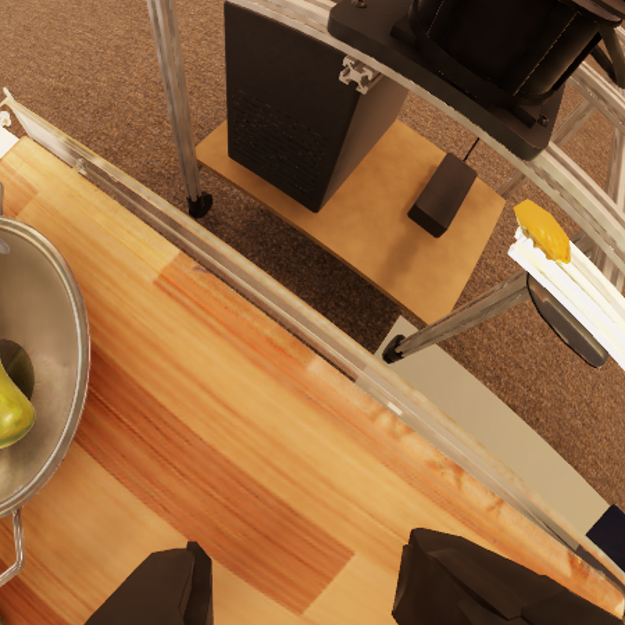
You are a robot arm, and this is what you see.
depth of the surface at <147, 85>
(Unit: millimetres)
786 millimeters

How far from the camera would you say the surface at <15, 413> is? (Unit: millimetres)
98 millimeters

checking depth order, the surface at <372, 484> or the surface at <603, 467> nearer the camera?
the surface at <372, 484>

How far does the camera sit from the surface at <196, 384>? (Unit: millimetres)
131 millimeters

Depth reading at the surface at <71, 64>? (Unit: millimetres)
778 millimeters

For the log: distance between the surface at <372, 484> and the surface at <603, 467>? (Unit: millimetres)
934 millimeters

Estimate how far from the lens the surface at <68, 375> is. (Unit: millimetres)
115 millimeters

